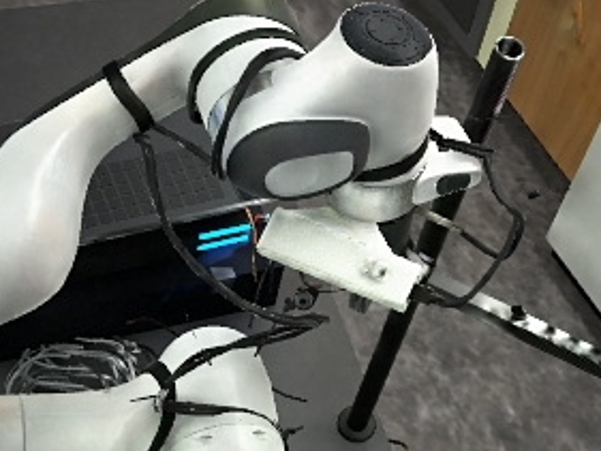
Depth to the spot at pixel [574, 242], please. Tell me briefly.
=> The depth is 292 cm.
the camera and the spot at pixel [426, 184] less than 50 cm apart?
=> No.
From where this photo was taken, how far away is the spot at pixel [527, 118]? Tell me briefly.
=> Around 320 cm.
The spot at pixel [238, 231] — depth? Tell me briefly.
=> 178 cm from the camera.
